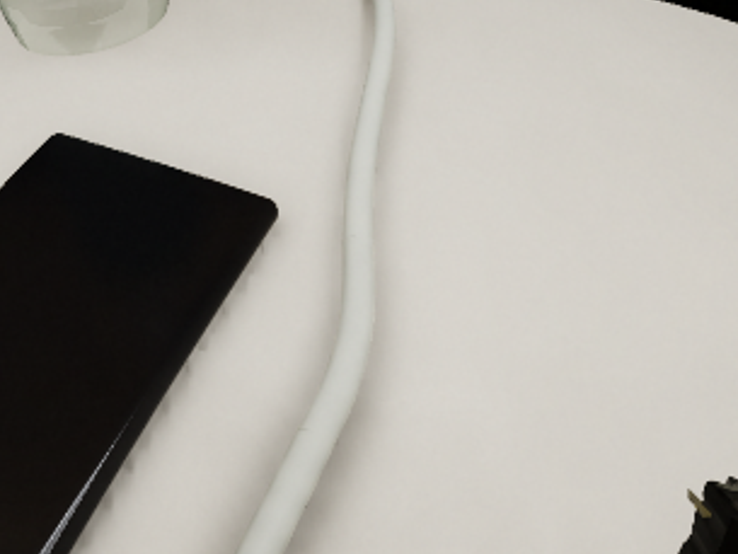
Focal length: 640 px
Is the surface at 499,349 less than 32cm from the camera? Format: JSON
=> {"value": true}
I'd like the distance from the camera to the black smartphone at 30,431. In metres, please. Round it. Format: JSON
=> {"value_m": 0.11}
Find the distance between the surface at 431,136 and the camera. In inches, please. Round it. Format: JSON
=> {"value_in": 8}
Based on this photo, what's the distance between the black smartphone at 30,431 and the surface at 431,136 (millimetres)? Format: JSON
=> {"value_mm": 141}
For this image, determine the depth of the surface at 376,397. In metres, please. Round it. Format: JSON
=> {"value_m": 0.14}
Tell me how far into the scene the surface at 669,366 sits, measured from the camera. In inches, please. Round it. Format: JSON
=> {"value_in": 6}
